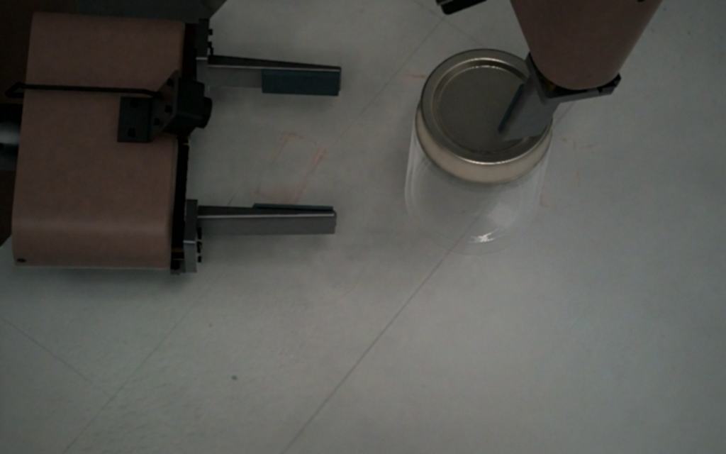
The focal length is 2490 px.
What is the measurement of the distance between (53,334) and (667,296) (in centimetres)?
33.9

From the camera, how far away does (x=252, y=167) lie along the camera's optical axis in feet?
4.610

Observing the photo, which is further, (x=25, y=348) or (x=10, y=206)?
(x=10, y=206)

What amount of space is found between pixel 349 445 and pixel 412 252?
4.75 inches

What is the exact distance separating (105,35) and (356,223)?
17.5 centimetres

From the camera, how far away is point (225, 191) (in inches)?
55.03

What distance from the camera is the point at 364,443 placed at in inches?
52.52

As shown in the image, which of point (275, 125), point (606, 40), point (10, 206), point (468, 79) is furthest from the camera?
point (10, 206)

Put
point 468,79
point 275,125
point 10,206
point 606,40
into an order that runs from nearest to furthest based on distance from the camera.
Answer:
point 606,40 → point 468,79 → point 275,125 → point 10,206

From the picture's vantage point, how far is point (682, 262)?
138.9 cm

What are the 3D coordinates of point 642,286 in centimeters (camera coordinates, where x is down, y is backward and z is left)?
(3.3, -138.2, -15.5)

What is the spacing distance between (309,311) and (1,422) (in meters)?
0.178

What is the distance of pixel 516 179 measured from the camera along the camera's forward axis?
51.56 inches

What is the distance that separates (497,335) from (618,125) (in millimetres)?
151

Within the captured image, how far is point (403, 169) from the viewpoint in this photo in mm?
1408

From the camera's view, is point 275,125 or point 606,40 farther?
point 275,125

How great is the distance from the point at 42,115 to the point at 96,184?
0.168 feet

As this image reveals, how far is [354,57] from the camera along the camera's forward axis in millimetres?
1440

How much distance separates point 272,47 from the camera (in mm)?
1441

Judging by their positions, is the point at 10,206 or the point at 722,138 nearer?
the point at 722,138

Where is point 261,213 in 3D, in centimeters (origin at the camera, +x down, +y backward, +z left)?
(-0.7, -132.6, 5.4)

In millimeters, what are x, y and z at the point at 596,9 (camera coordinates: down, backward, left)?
(-97, -1105, -104)

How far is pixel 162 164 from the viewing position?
1.325 meters
